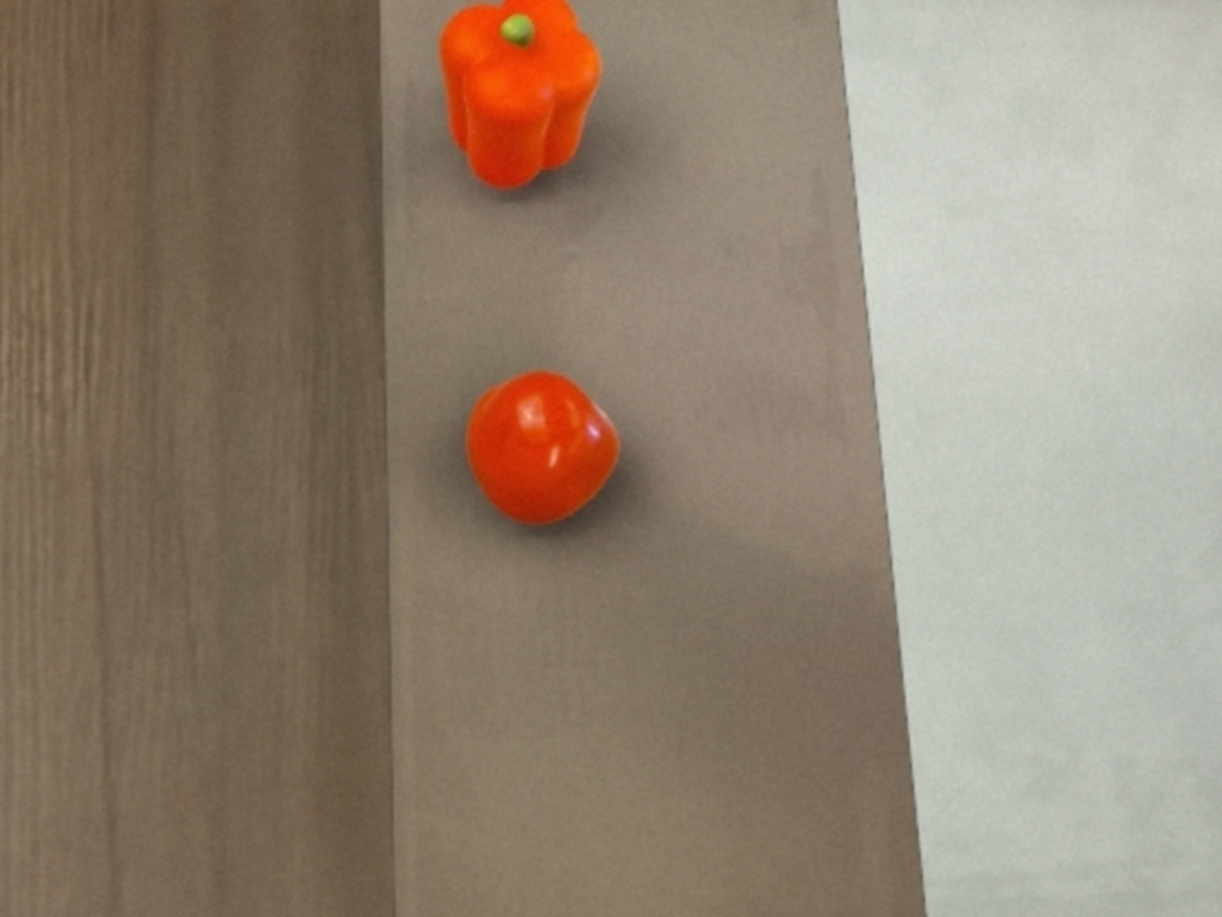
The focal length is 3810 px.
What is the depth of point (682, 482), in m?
1.16
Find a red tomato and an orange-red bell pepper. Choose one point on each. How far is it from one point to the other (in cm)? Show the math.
Red tomato: at (519, 460), depth ≈ 112.9 cm
Orange-red bell pepper: at (500, 56), depth ≈ 117.4 cm
Offset across the image ≈ 12.5 cm
Depth offset = 117.4 - 112.9 = 4.5 cm
Distance = sqrt(offset across the image^2 + depth offset^2) = sqrt(12.5^2 + 4.5^2) = 13.3 cm
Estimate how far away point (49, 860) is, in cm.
124.1
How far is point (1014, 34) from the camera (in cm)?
227.5
